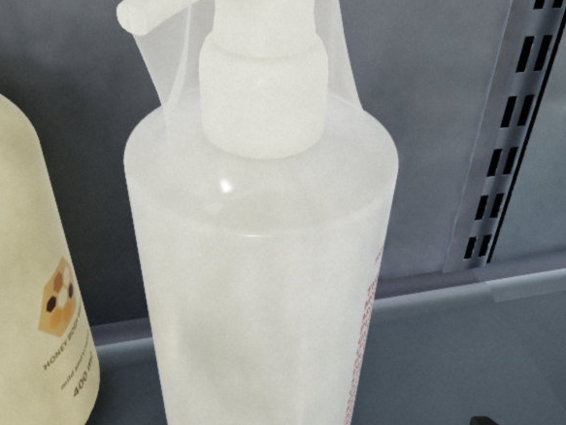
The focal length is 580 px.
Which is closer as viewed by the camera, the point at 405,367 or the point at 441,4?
the point at 441,4

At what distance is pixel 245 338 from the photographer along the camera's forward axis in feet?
0.401

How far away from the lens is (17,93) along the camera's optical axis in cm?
18.5

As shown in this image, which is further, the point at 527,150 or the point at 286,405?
the point at 527,150

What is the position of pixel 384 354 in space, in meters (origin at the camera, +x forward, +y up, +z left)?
(0.246, -0.060, -0.043)

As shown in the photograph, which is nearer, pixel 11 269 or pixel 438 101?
pixel 11 269

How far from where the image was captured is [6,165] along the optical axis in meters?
0.142

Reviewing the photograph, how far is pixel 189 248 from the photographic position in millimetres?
110

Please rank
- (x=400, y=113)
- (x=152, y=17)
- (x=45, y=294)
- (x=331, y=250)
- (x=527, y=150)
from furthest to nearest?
1. (x=527, y=150)
2. (x=400, y=113)
3. (x=45, y=294)
4. (x=331, y=250)
5. (x=152, y=17)

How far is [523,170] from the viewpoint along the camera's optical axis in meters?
0.258

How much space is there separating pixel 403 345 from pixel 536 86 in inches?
4.72

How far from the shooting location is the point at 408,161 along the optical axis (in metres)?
0.240

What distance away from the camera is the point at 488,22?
20.9cm

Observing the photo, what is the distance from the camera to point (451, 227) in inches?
10.63

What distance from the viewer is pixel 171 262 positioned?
11.6cm

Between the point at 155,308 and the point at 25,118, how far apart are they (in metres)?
0.068

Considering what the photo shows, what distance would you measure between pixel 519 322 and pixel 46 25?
0.224 meters

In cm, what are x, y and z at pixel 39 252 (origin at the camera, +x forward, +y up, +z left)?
(15.9, -1.1, 6.6)

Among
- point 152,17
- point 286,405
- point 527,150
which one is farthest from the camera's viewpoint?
point 527,150

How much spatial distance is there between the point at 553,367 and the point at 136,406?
6.73 inches

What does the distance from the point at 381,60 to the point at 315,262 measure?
0.393 ft

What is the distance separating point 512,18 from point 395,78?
0.046m

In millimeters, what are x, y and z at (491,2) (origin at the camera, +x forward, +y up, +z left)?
(204, 74, -74)
